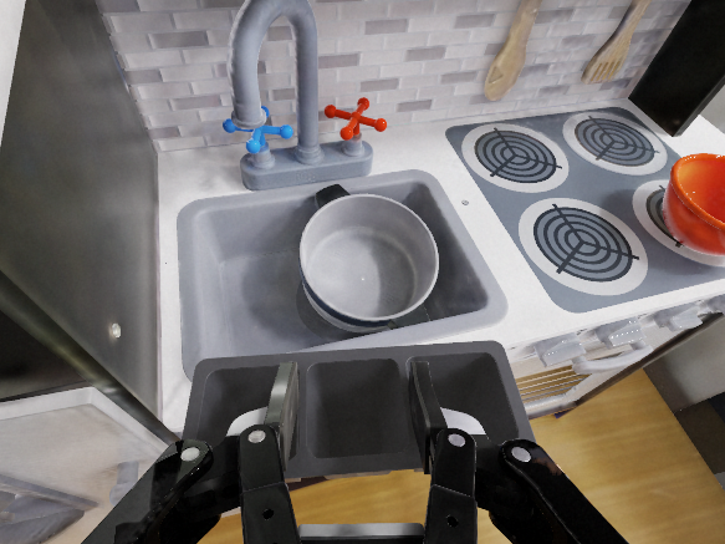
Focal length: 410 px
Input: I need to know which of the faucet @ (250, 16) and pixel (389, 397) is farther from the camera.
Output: The faucet @ (250, 16).
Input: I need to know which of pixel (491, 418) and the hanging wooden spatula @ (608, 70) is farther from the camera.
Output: The hanging wooden spatula @ (608, 70).
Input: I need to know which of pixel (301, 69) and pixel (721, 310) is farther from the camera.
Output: Pixel (721, 310).
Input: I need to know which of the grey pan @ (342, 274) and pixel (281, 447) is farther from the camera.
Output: The grey pan @ (342, 274).
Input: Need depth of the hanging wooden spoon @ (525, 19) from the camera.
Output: About 0.40 m.
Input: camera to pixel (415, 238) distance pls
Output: About 0.40 m.
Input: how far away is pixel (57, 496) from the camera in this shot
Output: About 0.30 m.
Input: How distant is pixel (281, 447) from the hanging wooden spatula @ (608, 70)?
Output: About 0.56 m.
